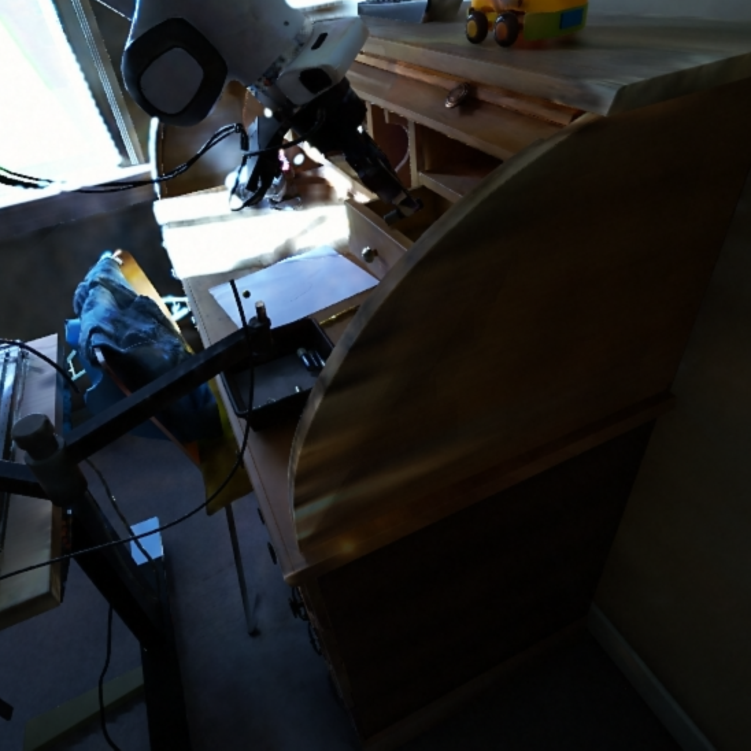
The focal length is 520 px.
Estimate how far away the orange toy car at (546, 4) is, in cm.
51.1
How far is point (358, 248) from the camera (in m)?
0.754
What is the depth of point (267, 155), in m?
0.516
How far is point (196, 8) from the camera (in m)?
0.453
